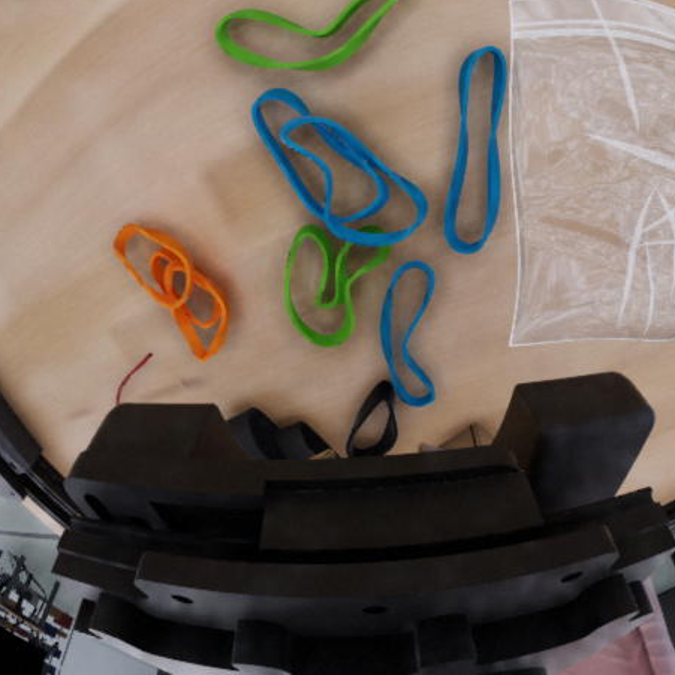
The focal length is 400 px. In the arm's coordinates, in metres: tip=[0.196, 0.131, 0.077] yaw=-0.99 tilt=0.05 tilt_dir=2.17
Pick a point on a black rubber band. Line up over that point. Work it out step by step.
Black rubber band: pixel (389, 440)
Going straight down, the gripper lands at: (377, 402)
Error right in the picture: about 0.005 m
Error up in the picture: about -0.031 m
Picture right, in the arm's axes = (cos(yaw), sin(yaw)) = (cos(-0.99), sin(-0.99)) = (0.549, -0.836)
Picture up, in the arm's axes = (-sin(yaw), cos(yaw)) = (0.836, 0.549)
Move = error right * picture right + error up * picture up = 0.005 * (0.549, -0.836) + (-0.031) * (0.836, 0.549) = (-0.023, -0.021) m
New position = tip + move = (0.196, 0.131) + (-0.023, -0.021) = (0.173, 0.110) m
Length of the move = sqrt((-0.023)^2 + (-0.021)^2) = 0.031 m
Already lined up (within 0.02 m)? 0.031 >= 0.02, so no
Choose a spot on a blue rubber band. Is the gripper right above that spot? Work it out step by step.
Blue rubber band: pixel (461, 157)
Going straight down, the gripper lands at: (377, 402)
Error right in the picture: about 0.036 m
Error up in the picture: about 0.110 m
Picture right, in the arm's axes = (cos(yaw), sin(yaw)) = (cos(-0.99), sin(-0.99)) = (0.549, -0.836)
Picture up, in the arm's axes = (-sin(yaw), cos(yaw)) = (0.836, 0.549)
Move = error right * picture right + error up * picture up = 0.036 * (0.549, -0.836) + 0.110 * (0.836, 0.549) = (0.112, 0.030) m
New position = tip + move = (0.196, 0.131) + (0.112, 0.030) = (0.308, 0.161) m
Length of the move = sqrt(0.112^2 + 0.030^2) = 0.116 m
Lined up (within 0.02 m)? 0.116 >= 0.02, so no
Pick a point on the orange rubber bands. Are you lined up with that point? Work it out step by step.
Orange rubber bands: pixel (195, 344)
Going straight down, the gripper lands at: (377, 402)
Error right in the picture: about -0.080 m
Error up in the picture: about 0.040 m
Picture right, in the arm's axes = (cos(yaw), sin(yaw)) = (cos(-0.99), sin(-0.99)) = (0.549, -0.836)
Picture up, in the arm's axes = (-sin(yaw), cos(yaw)) = (0.836, 0.549)
Move = error right * picture right + error up * picture up = -0.080 * (0.549, -0.836) + 0.040 * (0.836, 0.549) = (-0.010, 0.089) m
New position = tip + move = (0.196, 0.131) + (-0.010, 0.089) = (0.186, 0.220) m
Length of the move = sqrt((-0.010)^2 + 0.089^2) = 0.090 m
Lined up (within 0.02 m)? 0.090 >= 0.02, so no
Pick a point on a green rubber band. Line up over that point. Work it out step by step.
Green rubber band: pixel (343, 289)
Going straight down, the gripper lands at: (377, 402)
Error right in the picture: about -0.011 m
Error up in the picture: about 0.058 m
Picture right, in the arm's axes = (cos(yaw), sin(yaw)) = (cos(-0.99), sin(-0.99)) = (0.549, -0.836)
Picture up, in the arm's axes = (-sin(yaw), cos(yaw)) = (0.836, 0.549)
Move = error right * picture right + error up * picture up = -0.011 * (0.549, -0.836) + 0.058 * (0.836, 0.549) = (0.042, 0.041) m
New position = tip + move = (0.196, 0.131) + (0.042, 0.041) = (0.238, 0.172) m
Length of the move = sqrt(0.042^2 + 0.041^2) = 0.059 m
Already lined up (within 0.02 m)? 0.059 >= 0.02, so no
